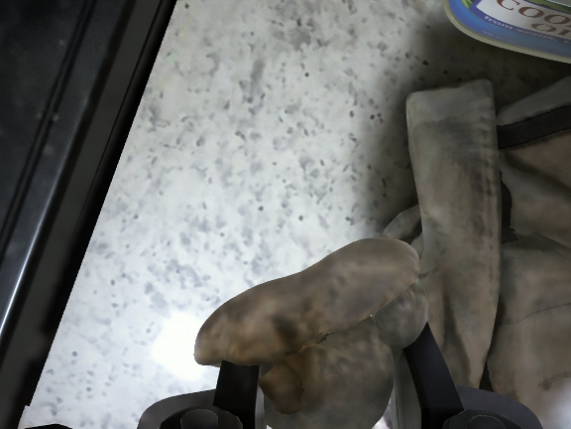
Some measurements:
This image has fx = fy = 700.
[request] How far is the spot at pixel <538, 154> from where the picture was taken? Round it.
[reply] The camera is 33 cm from the spot at pixel <538, 154>.
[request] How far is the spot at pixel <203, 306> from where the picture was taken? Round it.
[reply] The camera is 39 cm from the spot at pixel <203, 306>.
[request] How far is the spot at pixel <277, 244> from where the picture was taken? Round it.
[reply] The camera is 39 cm from the spot at pixel <277, 244>.
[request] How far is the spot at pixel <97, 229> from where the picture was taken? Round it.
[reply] The camera is 39 cm from the spot at pixel <97, 229>.
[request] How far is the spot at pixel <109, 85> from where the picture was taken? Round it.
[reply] The camera is 34 cm from the spot at pixel <109, 85>.
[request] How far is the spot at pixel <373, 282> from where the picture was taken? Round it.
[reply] The camera is 12 cm from the spot at pixel <373, 282>.
